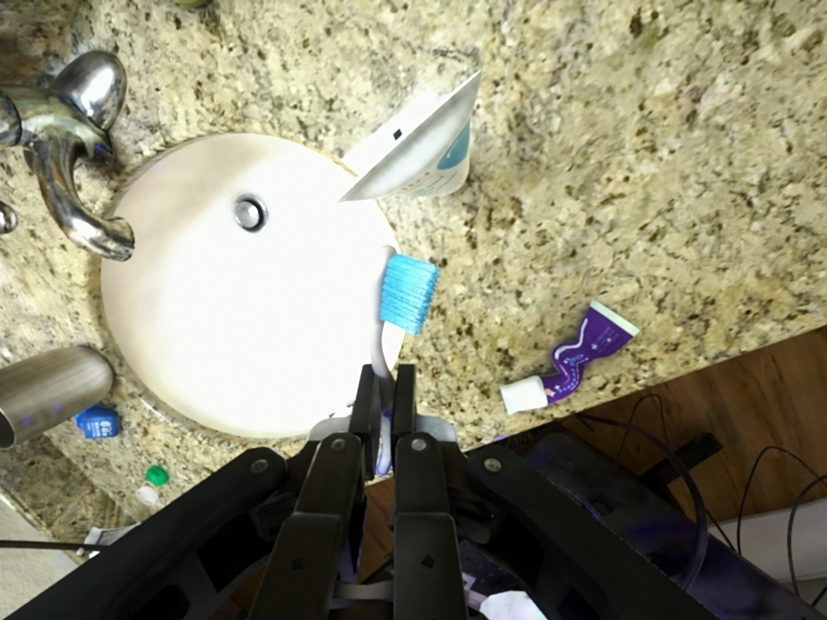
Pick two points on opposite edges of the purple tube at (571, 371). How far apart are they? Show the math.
Actual size ≈ 10.0 cm
Opposite edges: (547, 403), (616, 314)
Size in the image = √((616 − 547)² + (403 − 314)²) = 113 px
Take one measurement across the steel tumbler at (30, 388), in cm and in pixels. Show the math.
Actual size ≈ 8.3 cm
Opposite edges: (18, 361), (49, 429)
Size in the image = √((49 − 18)² + (429 − 361)²) = 75 px
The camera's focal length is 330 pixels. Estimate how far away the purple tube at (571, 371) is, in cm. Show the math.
Distance from the camera = focal length × actual size / size in the image = 330 × 10.0 / 113 = 29.2 cm
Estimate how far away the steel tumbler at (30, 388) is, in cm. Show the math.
Distance from the camera = focal length × actual size / size in the image = 330 × 8.3 / 75 = 36.5 cm
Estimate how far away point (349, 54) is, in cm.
26.2
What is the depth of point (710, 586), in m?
0.535
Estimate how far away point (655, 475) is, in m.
1.218
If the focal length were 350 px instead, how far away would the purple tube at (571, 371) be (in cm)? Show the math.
Distance from the camera = focal length × actual size / size in the image = 350 × 10.0 / 113 = 31.0 cm
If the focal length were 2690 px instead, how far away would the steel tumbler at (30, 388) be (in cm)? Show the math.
Distance from the camera = focal length × actual size / size in the image = 2690 × 8.3 / 75 = 297.7 cm
